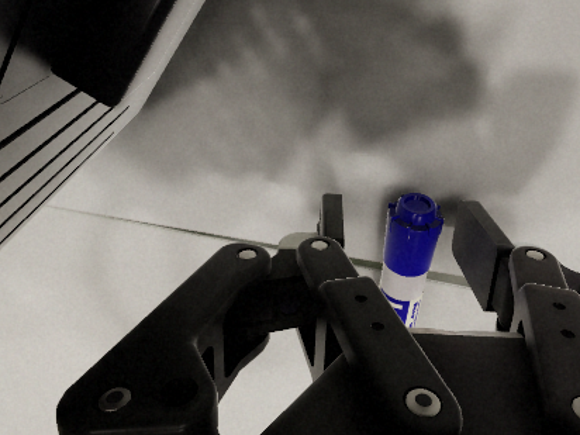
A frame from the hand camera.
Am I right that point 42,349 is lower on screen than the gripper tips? yes
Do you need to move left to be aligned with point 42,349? yes
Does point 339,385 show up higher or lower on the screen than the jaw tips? lower
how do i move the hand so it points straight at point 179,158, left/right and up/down left by 0.080 m, up by 0.021 m
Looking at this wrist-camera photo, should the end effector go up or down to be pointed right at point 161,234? down
